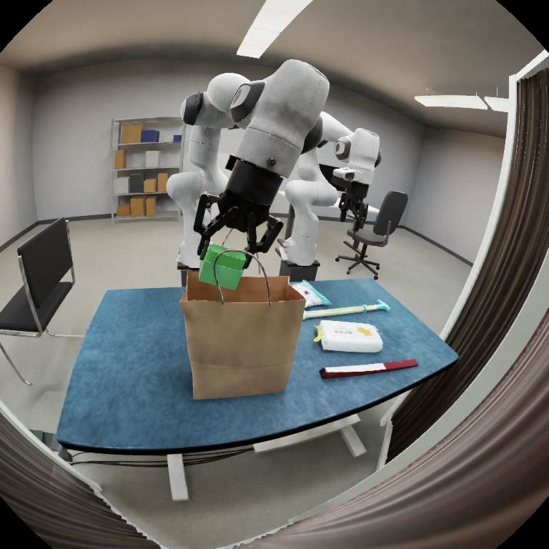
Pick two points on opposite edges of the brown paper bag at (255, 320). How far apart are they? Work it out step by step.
Physical size: about 20.6 cm
Edge pixels: (185, 329), (303, 314)
Apparent size = sqrt((303 - 185)^2 + (329 - 314)^2) = 119 px
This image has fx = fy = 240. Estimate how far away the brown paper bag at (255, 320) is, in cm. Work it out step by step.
Distance = focal length * physical size / apparent size = 240 * 20.6 / 119 = 41.5 cm
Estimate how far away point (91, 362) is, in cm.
47.4
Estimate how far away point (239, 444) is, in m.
0.403
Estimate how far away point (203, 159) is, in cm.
76.9
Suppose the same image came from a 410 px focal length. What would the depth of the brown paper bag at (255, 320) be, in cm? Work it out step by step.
Distance = focal length * physical size / apparent size = 410 * 20.6 / 119 = 71.0 cm
